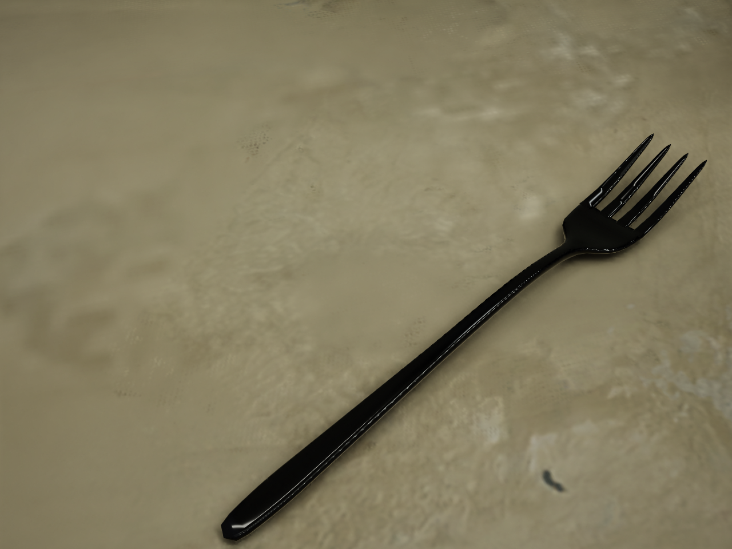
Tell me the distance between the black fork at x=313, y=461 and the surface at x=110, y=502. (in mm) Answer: Around 52 mm
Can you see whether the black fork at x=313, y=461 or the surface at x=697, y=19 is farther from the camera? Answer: The surface at x=697, y=19
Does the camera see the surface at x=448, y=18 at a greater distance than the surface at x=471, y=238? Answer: Yes
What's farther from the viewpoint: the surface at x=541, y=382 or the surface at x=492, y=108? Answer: The surface at x=492, y=108
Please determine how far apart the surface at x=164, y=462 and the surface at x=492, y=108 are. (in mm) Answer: Around 189 mm
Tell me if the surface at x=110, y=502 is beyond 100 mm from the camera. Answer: Yes
